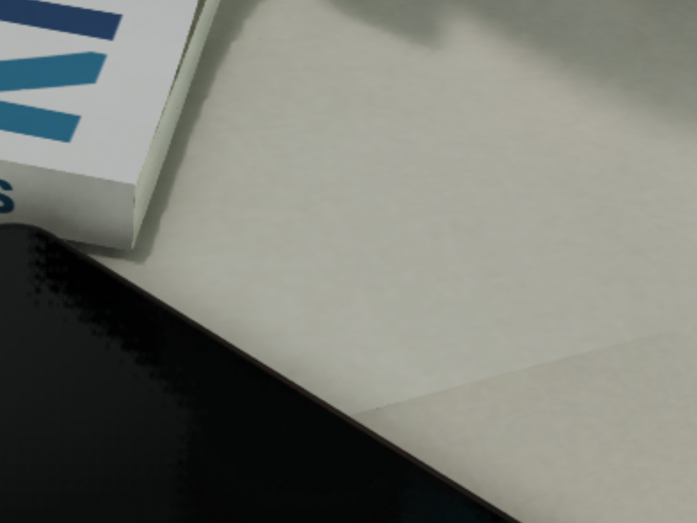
Operator: what is distance of the point at (342, 454) to the camera
Robot: Approx. 0.214 meters
Operator: Could you work out the distance between the point at (365, 509) and the point at (114, 210)?
Robot: Approx. 0.076 meters
Operator: How far does the point at (114, 210) lie from the point of view of this shot?
Robot: Approx. 0.249 meters
Operator: What's the depth to the point at (127, 493)?
Robot: Approx. 0.203 meters
